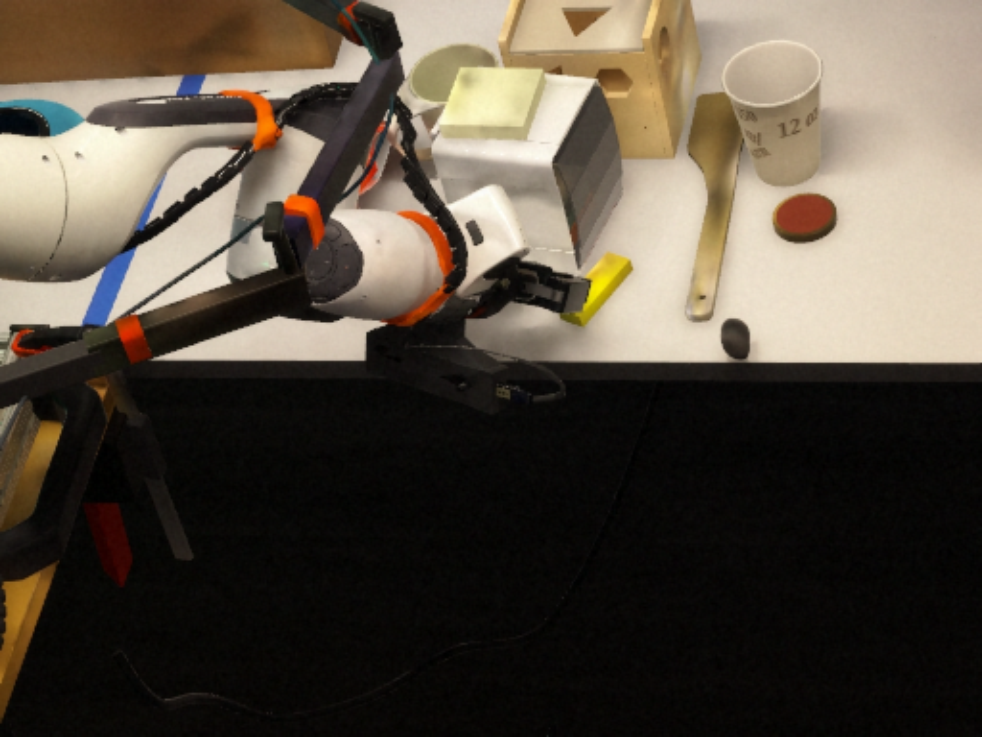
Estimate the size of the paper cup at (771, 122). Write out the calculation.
Real size ≈ 12.9 cm
Opposite edges: (771, 40), (771, 186)
Size in the image = 186 - 40 = 146 px
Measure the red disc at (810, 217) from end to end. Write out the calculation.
Real size ≈ 5.6 cm
Opposite edges: (773, 223), (836, 213)
Size in the image = √((836 - 773)² + (223 - 213)²) = 64 px
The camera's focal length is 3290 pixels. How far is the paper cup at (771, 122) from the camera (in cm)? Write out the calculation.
Distance = focal length · real size / size in the image = 3290 · 12.9 / 146 = 290.7 cm
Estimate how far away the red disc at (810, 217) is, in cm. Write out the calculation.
Distance = focal length · real size / size in the image = 3290 · 5.6 / 64 = 287.9 cm
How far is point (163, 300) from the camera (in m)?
2.99
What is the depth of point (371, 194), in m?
3.04
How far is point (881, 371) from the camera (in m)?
2.76
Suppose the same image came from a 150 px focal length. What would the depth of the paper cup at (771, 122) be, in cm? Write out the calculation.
Distance = focal length · real size / size in the image = 150 · 12.9 / 146 = 13.3 cm
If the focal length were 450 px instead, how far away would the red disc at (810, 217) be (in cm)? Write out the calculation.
Distance = focal length · real size / size in the image = 450 · 5.6 / 64 = 39.4 cm
